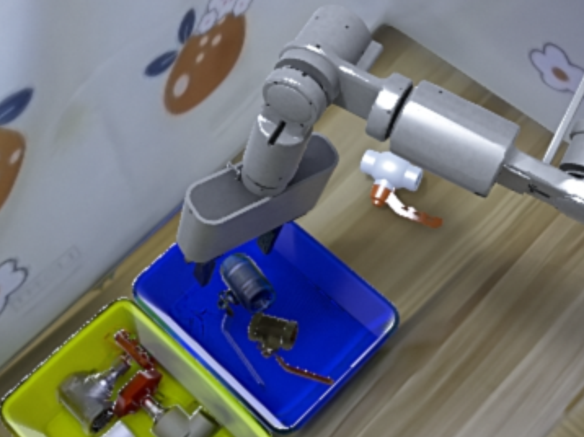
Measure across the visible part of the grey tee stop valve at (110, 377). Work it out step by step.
Actual size ≈ 9.9 cm
Edge pixels: (73, 414), (140, 348)
Size in pixels = √((140 − 73)² + (414 − 348)²) = 94 px
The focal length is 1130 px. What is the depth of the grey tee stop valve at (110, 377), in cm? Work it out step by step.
Distance from the camera = focal length × actual size / size in pixels = 1130 × 9.9 / 94 = 119.0 cm
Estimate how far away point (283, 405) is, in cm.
123.6
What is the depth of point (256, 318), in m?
1.260
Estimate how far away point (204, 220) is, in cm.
104.8
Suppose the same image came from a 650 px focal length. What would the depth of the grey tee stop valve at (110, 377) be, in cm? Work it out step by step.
Distance from the camera = focal length × actual size / size in pixels = 650 × 9.9 / 94 = 68.5 cm
